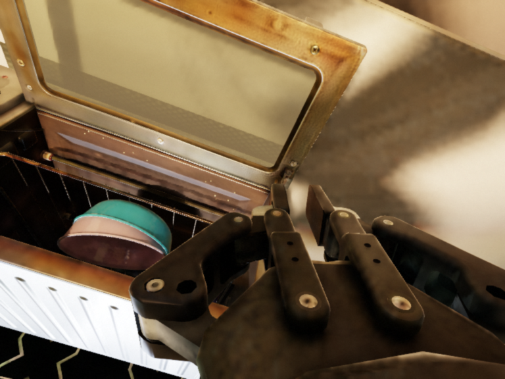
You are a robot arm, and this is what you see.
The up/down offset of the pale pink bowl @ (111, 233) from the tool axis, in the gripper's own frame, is 3 inches down.
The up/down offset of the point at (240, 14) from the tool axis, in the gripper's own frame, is 5 inches up.
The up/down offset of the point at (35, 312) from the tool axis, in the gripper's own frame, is 7 inches down.
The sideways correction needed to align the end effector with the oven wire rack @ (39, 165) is 10 inches left.
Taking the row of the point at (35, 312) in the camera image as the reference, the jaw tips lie above it.
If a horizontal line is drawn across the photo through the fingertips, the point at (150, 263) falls below it.
